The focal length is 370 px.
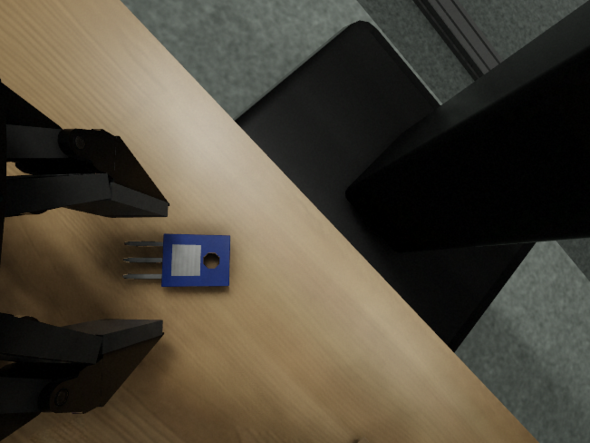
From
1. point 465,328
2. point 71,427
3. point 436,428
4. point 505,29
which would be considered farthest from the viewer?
point 505,29

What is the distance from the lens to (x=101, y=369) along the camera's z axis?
119 millimetres

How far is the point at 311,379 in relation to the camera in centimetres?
20.3

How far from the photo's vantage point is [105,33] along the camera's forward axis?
203 mm

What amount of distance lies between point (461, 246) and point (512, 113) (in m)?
0.22

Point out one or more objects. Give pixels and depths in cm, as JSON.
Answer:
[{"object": "blue transistor", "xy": [181, 273], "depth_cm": 18.5}]

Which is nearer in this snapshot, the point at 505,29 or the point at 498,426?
the point at 498,426

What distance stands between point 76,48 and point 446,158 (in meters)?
0.31

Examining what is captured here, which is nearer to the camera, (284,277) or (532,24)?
(284,277)

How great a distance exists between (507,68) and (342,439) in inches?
14.68

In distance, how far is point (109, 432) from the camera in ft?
0.59

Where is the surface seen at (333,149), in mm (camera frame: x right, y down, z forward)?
(68, -121, 625)

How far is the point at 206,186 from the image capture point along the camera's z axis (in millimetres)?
204

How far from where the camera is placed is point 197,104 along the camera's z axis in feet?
0.69

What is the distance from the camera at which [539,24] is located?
1050mm

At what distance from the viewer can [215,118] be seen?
21.0cm

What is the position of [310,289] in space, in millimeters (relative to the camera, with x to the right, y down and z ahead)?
(10, 39, 209)

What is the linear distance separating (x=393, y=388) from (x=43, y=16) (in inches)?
10.79
